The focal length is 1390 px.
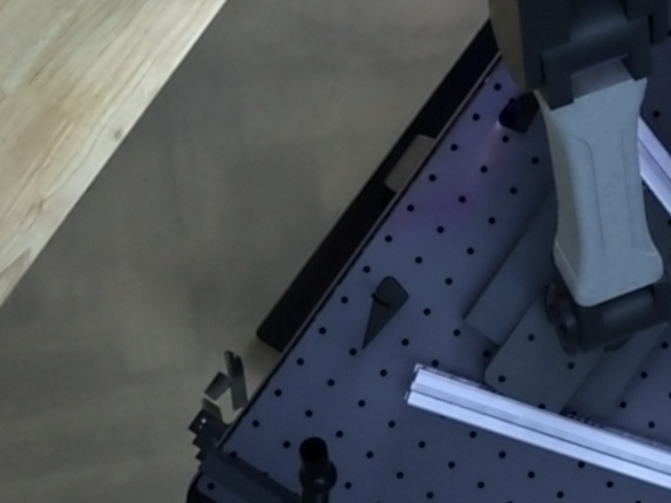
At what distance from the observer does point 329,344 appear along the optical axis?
1.126 meters

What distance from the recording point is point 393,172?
1.798m

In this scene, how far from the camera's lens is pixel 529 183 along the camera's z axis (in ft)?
3.673

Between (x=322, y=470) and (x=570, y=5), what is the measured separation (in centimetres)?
34.1

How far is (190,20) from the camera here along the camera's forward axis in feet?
3.808

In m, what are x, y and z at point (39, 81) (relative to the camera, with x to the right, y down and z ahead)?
(-0.240, -0.139, 1.159)

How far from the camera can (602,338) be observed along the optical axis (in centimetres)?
97.8

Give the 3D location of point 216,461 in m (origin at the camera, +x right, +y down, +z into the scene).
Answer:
(-0.090, 0.160, 1.099)

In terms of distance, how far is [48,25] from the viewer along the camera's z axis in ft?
3.787

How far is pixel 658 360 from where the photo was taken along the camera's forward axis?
1.143 m

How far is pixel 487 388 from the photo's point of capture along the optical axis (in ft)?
3.694

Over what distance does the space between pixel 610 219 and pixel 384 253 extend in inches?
10.38

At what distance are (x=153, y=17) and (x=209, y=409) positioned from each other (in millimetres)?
366

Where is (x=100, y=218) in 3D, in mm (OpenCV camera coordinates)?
(-307, -45, 1877)

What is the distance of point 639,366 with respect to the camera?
1143mm
